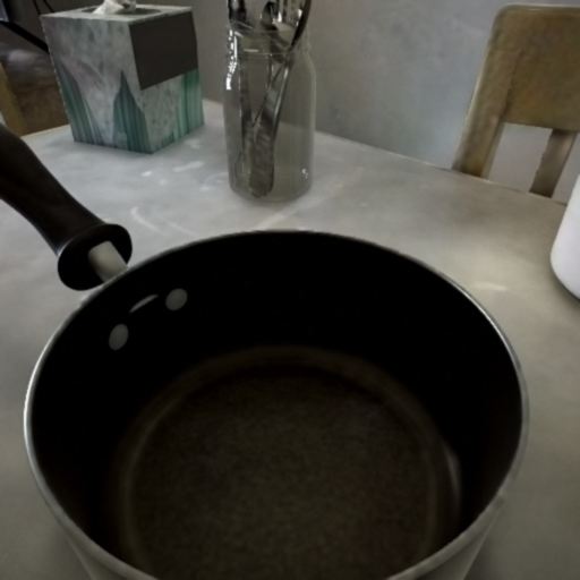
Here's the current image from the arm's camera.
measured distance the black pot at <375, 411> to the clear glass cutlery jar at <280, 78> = 0.26 m.
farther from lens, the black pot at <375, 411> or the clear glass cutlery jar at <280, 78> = The clear glass cutlery jar.
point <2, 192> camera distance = 0.22 m.
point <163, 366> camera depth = 0.24 m.
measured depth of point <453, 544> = 0.11 m.
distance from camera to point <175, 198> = 0.44 m.
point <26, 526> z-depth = 0.20 m.
